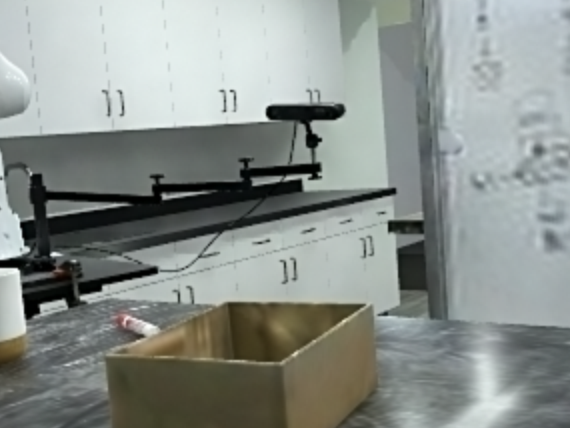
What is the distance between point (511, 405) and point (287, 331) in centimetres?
23.7

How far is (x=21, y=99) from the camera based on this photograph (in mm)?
1678

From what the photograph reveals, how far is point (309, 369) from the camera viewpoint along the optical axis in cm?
68.1

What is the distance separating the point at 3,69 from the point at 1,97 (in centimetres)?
5.5

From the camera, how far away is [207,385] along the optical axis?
0.660 m

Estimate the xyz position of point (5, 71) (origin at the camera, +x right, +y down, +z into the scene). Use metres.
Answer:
(-0.550, -0.280, 1.655)

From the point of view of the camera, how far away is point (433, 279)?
1.859 meters

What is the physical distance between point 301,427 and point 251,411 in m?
0.044

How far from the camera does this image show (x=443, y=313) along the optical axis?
6.105ft

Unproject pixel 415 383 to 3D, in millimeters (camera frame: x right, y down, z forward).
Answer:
(130, 169, 845)

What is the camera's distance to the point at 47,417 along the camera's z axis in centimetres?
82.4

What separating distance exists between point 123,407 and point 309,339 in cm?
23.7

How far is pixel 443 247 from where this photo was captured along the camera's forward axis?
184.5cm

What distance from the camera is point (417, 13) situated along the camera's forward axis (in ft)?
5.933

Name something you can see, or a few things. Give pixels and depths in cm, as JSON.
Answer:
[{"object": "brown cardboard box", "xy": [285, 391], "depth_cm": 63.5}]
